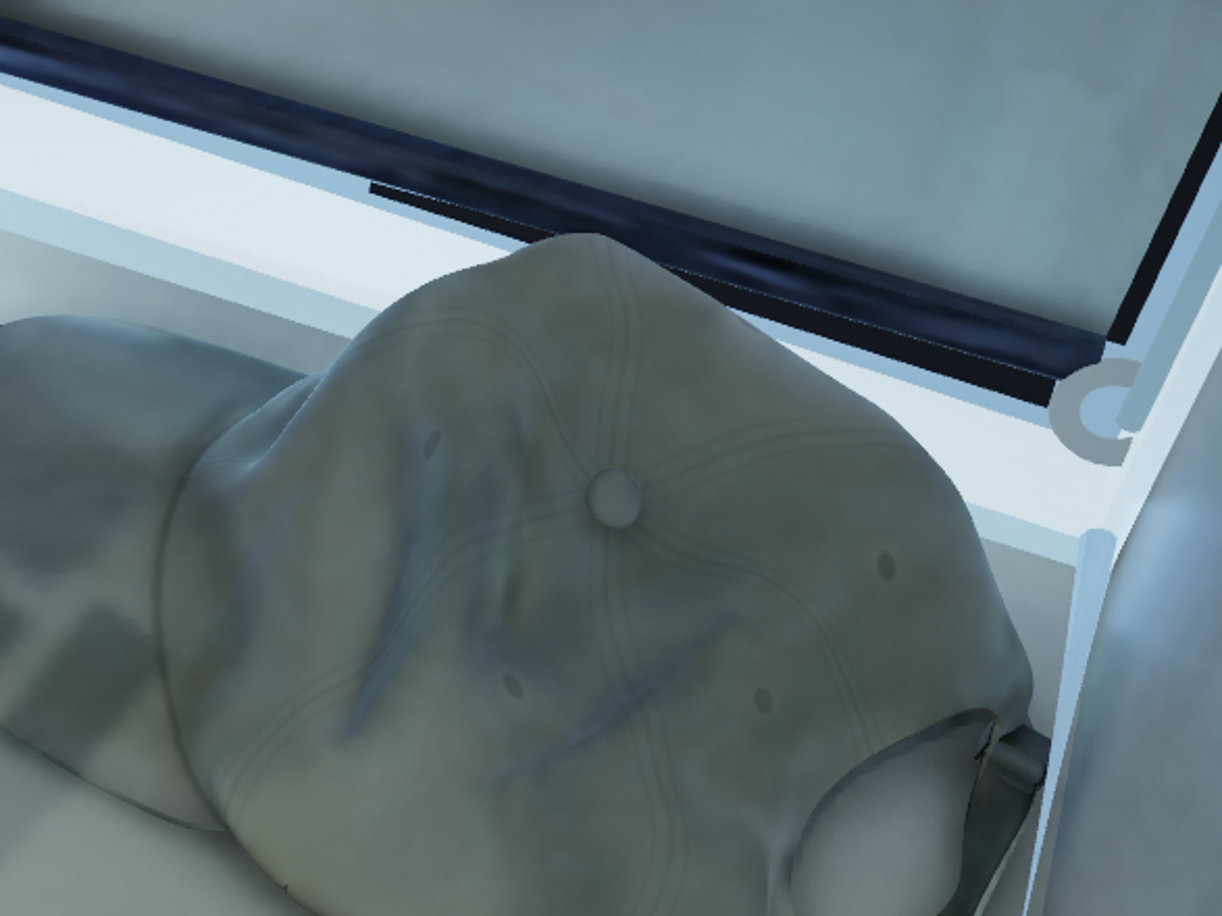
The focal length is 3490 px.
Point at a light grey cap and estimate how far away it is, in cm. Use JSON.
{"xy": [631, 725], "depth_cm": 76.6}
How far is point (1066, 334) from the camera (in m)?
0.900
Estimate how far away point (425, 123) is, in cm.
91.3
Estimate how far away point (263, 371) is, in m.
0.879
